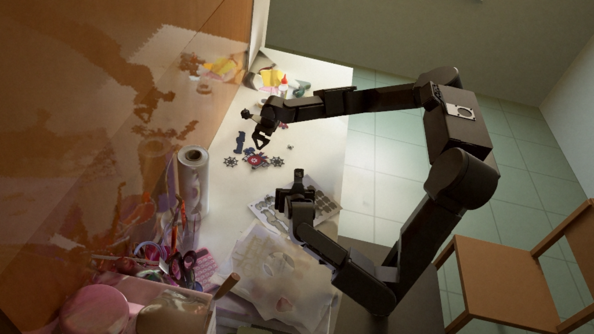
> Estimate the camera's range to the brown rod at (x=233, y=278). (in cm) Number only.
80.0
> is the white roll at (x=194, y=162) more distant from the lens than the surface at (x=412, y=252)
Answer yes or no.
yes
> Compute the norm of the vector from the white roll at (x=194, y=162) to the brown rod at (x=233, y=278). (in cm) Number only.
44.2
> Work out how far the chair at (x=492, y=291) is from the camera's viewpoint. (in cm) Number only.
163.2
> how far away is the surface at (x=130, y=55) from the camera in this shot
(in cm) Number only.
74.5
